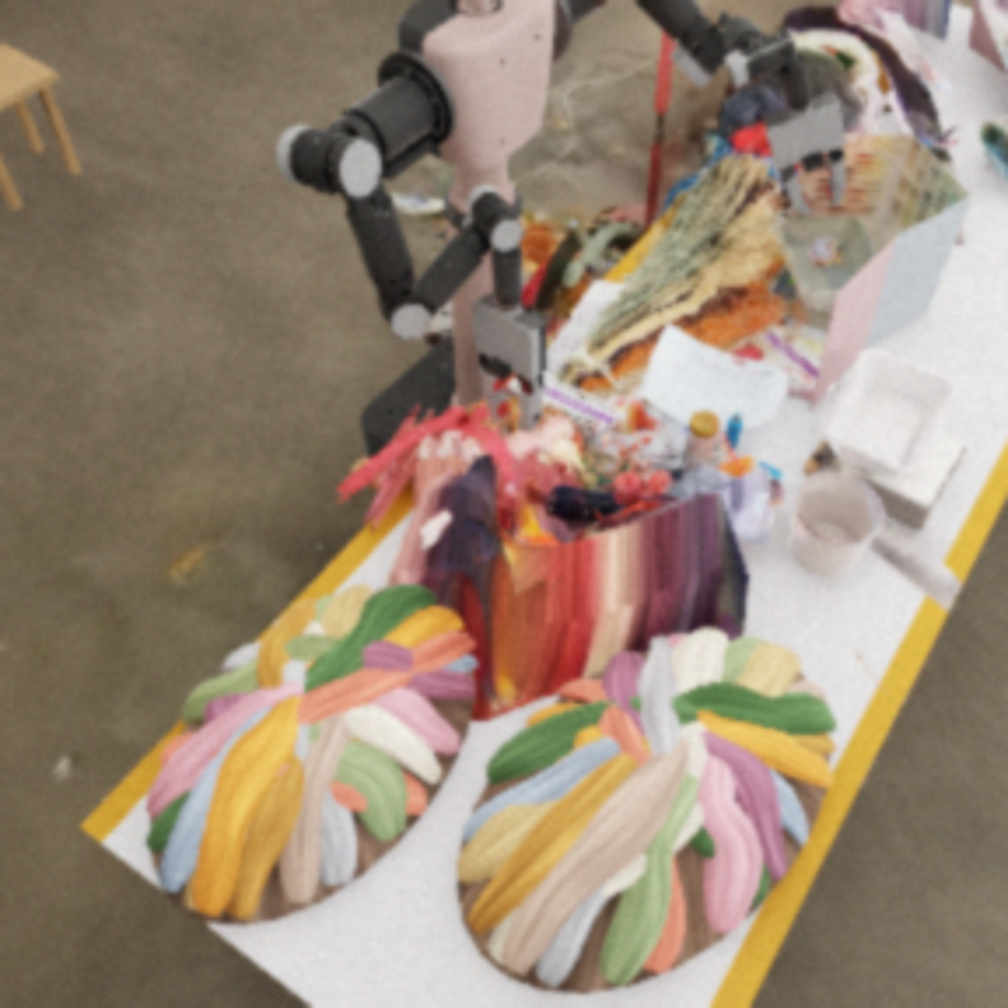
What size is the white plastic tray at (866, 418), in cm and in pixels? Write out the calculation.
True size ~ 20.1 cm
Edges: (837, 392), (935, 437)
Size in pixels = sqrt((935 - 837)**2 + (437 - 392)**2) = 108 px
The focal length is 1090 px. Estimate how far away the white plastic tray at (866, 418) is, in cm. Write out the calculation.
Distance from the camera = focal length * true size / size in pixels = 1090 * 20.1 / 108 = 202.9 cm
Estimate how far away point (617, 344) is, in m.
2.303
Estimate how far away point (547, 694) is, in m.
1.857
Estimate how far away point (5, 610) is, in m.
2.626
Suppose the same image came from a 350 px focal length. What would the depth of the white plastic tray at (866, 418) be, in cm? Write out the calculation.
Distance from the camera = focal length * true size / size in pixels = 350 * 20.1 / 108 = 65.1 cm
